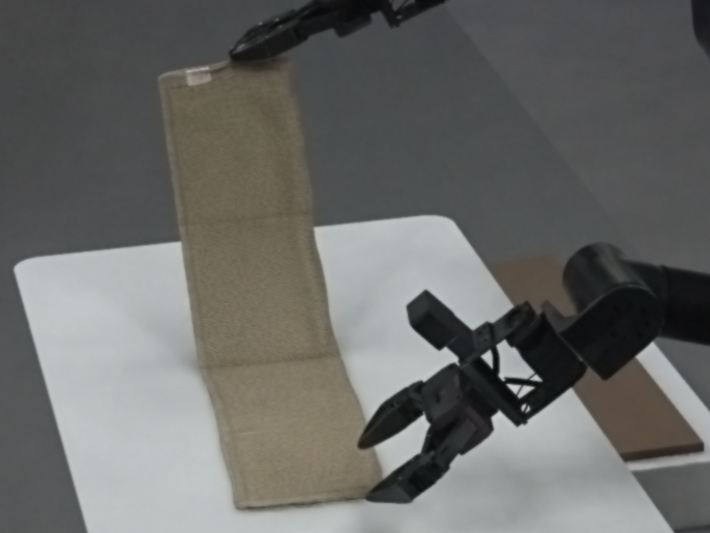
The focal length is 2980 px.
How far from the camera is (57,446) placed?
5.29 metres

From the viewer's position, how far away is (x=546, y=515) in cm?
314.9

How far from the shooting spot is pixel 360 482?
10.596 feet

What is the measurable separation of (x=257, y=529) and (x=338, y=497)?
106mm

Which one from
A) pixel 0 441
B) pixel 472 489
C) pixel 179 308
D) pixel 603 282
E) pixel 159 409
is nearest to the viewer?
pixel 603 282

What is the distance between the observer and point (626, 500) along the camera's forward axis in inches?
125.05

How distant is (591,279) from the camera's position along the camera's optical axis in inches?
118.85

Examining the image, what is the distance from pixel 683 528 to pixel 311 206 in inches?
56.34

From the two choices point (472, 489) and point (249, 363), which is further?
point (249, 363)

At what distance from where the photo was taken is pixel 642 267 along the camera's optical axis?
9.988ft

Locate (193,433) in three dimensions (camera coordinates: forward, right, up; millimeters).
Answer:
(3389, -184, -189)

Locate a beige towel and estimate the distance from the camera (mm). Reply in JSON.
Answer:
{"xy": [273, 300], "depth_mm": 3601}

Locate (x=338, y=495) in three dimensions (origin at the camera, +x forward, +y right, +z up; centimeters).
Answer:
(320.5, -1.7, -24.6)

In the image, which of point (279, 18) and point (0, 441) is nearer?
point (279, 18)

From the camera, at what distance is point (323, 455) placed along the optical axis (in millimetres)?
3304

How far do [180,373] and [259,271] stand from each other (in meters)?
0.16

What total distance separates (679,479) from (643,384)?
0.29 metres

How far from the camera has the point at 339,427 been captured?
337.2 cm
